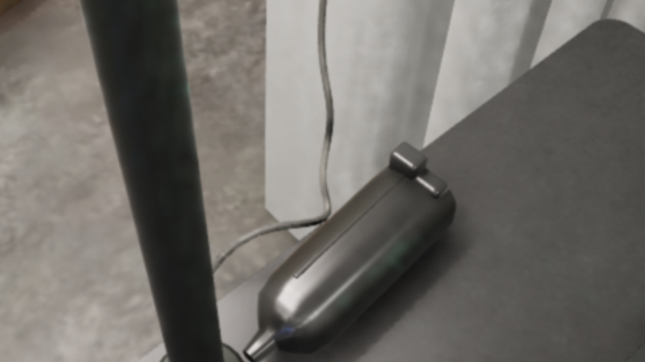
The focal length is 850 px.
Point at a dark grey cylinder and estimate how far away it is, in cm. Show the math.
Position in the image: (386, 239)
Edges: (251, 361), (435, 174)
Span in the image = √((435 − 251)² + (361 − 174)²) = 262 px
Real span ≈ 14.2 cm
Distance = focal length × real span / span in the image = 850 × 14.2 / 262 = 46.1 cm
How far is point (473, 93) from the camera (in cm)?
89.6
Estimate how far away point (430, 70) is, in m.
1.038
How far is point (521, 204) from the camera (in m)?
0.501
